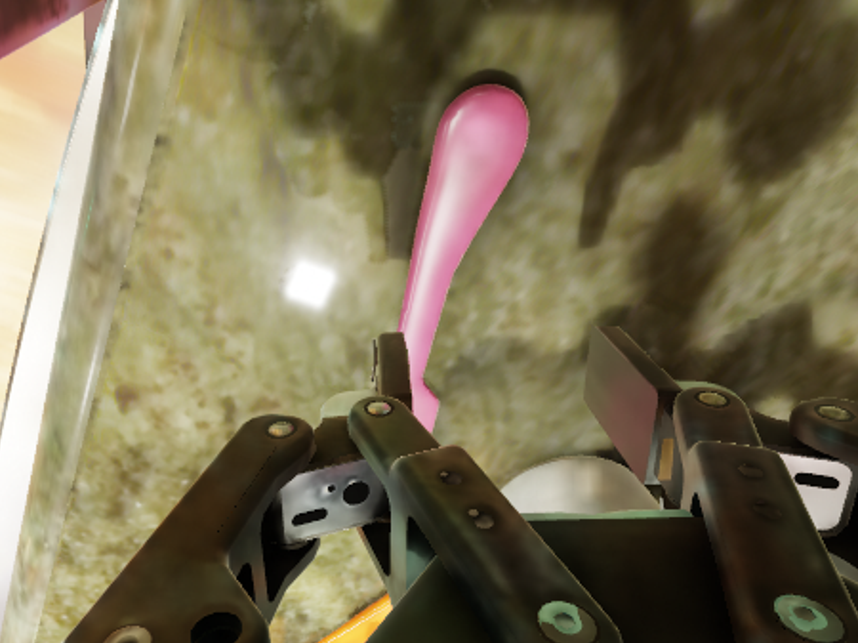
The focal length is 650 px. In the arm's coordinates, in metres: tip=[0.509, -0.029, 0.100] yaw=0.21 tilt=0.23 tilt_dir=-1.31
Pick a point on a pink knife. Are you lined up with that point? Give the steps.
Pink knife: at (452, 212)
Going straight down, the gripper lands at: (472, 294)
Offset right in the image ~ -0.009 m
Offset up in the image ~ 0.031 m
Image right, in the arm's axes = (cos(yaw), sin(yaw)) = (cos(0.21), sin(0.21)) = (0.978, 0.208)
Image up, in the arm's axes = (-sin(yaw), cos(yaw)) = (-0.208, 0.978)
Move = offset right * image right + offset up * image up = -0.009 * (0.978, 0.208) + 0.031 * (-0.208, 0.978) = (-0.015, 0.028) m
New position = tip + move = (0.509, -0.029) + (-0.015, 0.028) = (0.494, -0.001) m
Length of the move = sqrt((-0.015)**2 + 0.028**2) = 0.032 m
Lined up (within 0.02 m)? 0.032 >= 0.02, so no
